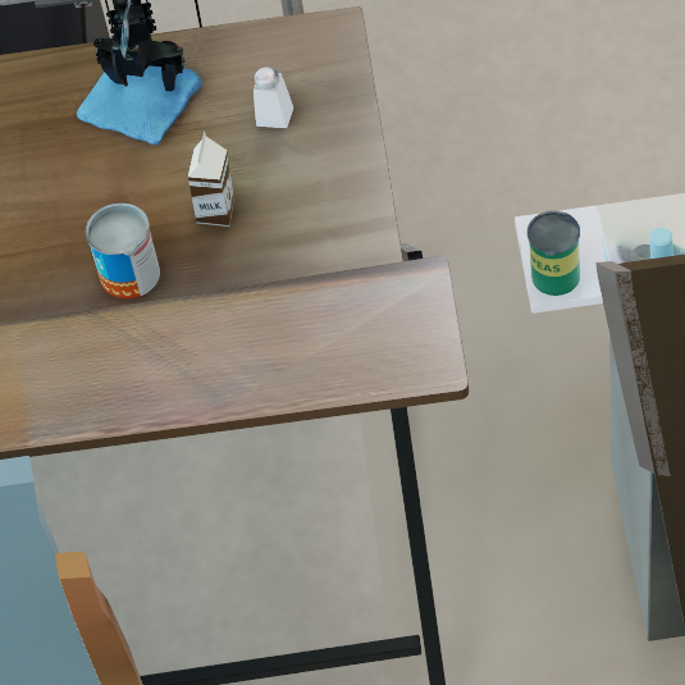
what length is the green can near [560, 233]
0.10 m

Measure the width of the green can near [560, 233] from the image.
0.06 m

